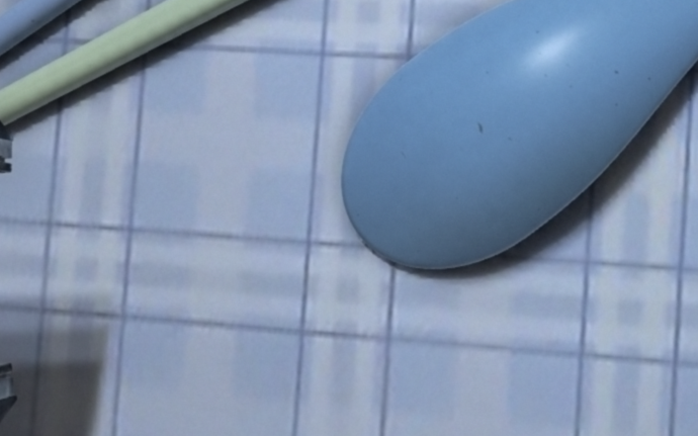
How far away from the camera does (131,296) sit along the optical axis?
8.37 inches

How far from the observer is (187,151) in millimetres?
211

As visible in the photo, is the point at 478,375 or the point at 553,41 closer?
the point at 553,41

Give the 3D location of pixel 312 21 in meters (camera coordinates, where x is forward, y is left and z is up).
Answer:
(0.207, 0.007, 0.037)

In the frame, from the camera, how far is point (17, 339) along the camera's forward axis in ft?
0.712

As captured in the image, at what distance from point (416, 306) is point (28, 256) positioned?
76 millimetres

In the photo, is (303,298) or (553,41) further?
(303,298)

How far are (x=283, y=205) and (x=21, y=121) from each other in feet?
0.181

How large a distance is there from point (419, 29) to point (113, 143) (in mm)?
63

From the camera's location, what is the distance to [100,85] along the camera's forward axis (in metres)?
0.215

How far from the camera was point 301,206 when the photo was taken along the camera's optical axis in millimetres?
207

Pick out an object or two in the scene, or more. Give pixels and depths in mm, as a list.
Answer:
- blue spoon (481, 172): 182 mm

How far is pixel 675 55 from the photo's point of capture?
18.1cm

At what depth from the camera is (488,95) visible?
0.179 metres

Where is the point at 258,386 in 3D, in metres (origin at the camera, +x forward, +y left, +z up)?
(0.207, 0.017, -0.031)

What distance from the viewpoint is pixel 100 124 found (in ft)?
0.705

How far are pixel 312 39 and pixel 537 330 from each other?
68mm
